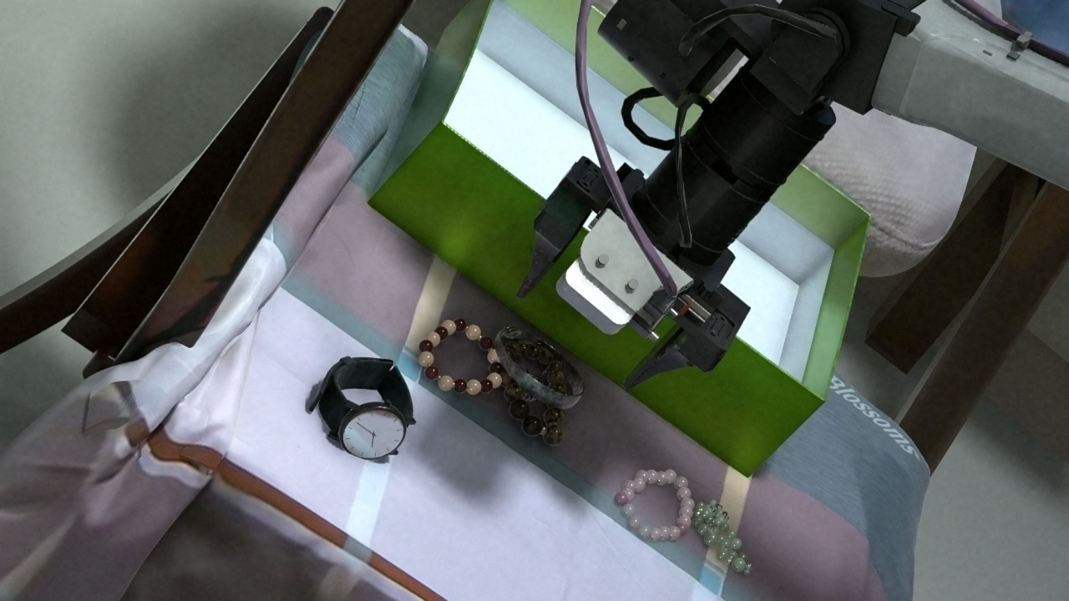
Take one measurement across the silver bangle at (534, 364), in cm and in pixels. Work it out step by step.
Physical size ≈ 5.8 cm
Edge pixels: (498, 333), (577, 401)
Size in the image = √((577 - 498)² + (401 - 333)²) = 104 px
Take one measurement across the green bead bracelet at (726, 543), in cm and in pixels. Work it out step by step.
Physical size ≈ 5.0 cm
Edge pixels: (699, 502), (747, 575)
Size in the image = √((747 - 699)² + (575 - 502)²) = 87 px
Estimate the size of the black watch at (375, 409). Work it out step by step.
Physical size ≈ 5.1 cm
Edge pixels: (323, 379), (407, 428)
Size in the image = √((407 - 323)² + (428 - 379)²) = 97 px
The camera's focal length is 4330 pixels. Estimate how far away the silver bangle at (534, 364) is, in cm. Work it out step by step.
Depth = focal length · physical size / size in the image = 4330 · 5.8 / 104 = 241.5 cm
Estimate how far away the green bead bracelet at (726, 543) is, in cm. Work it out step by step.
Depth = focal length · physical size / size in the image = 4330 · 5.0 / 87 = 248.9 cm
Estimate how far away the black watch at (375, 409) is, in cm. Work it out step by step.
Depth = focal length · physical size / size in the image = 4330 · 5.1 / 97 = 227.7 cm
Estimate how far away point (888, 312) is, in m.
3.49
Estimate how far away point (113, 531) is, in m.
2.23
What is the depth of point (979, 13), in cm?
223.2
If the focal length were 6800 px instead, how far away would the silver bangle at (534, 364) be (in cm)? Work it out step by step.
Depth = focal length · physical size / size in the image = 6800 · 5.8 / 104 = 379.2 cm
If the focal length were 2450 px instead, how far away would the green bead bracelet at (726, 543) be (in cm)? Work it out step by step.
Depth = focal length · physical size / size in the image = 2450 · 5.0 / 87 = 140.8 cm
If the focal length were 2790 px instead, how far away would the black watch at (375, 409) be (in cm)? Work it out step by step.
Depth = focal length · physical size / size in the image = 2790 · 5.1 / 97 = 146.7 cm
